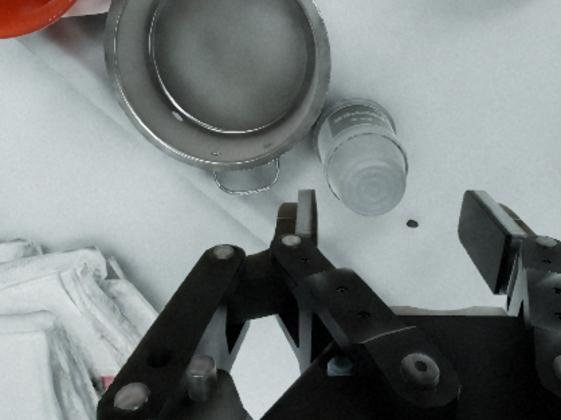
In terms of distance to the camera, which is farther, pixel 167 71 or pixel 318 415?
pixel 167 71

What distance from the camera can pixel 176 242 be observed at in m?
0.29

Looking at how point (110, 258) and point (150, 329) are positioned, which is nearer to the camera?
point (150, 329)

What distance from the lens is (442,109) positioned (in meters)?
0.23

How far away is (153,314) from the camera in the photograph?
28.0cm

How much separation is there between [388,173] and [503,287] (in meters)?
0.06

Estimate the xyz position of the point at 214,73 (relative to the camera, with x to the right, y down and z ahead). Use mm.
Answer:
(-35, -72, 229)

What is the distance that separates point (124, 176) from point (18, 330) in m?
0.10

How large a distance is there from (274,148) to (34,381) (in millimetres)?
174

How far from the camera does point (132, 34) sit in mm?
205

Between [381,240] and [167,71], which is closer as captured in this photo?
[167,71]

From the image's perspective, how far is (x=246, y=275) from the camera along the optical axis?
4.68 inches

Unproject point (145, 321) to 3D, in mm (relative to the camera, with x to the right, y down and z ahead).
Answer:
(-84, 70, 278)

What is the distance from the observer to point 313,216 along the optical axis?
139 millimetres

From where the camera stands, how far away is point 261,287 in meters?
0.12

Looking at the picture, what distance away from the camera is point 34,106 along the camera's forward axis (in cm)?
25.0

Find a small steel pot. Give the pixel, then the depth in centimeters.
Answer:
(248,81), 23.0 centimeters
